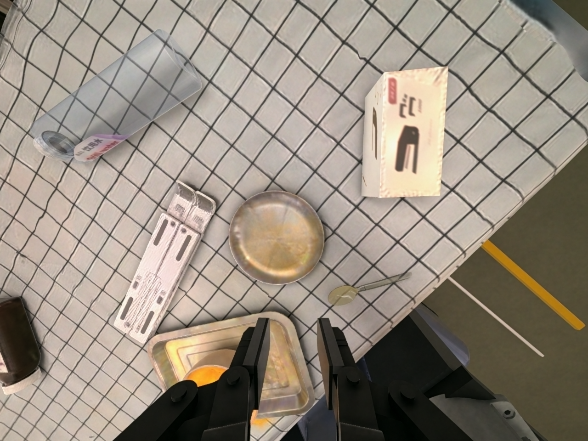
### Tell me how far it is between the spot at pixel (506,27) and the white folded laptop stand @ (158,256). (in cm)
53.5 cm

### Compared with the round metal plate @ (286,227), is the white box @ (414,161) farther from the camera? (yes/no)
no

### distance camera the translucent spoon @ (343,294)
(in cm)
28.8 cm

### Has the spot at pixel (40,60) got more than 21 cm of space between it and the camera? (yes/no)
yes

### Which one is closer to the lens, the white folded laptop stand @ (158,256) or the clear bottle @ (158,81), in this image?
the clear bottle

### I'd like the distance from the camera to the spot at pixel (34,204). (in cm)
31.7 cm

